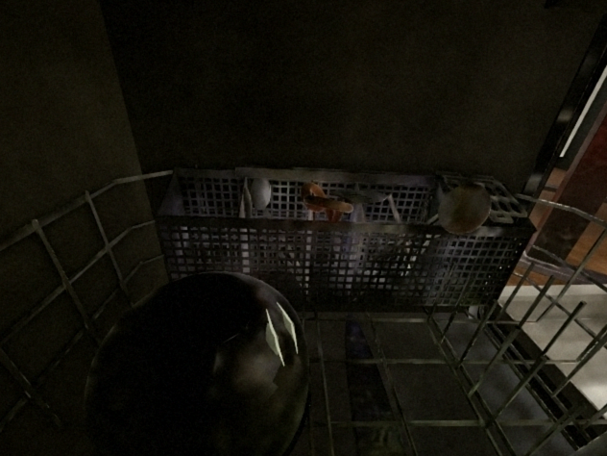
The camera sees the orange-brown utensil located at column 318, row 202 at a depth of 251 millimetres.
Relative to the camera, the spot at column 244, row 35 sits at a depth of 296 millimetres.
Of the black bowl located at column 229, row 360 and the cutlery basket located at column 390, row 279, the lower depth value goes to the black bowl.
In the real scene, the spot at column 84, row 22 and the black bowl located at column 229, row 360 are separated by 341 millimetres, point to point.
Looking through the camera, the serving spoon located at column 459, row 216 is about 293 millimetres away.
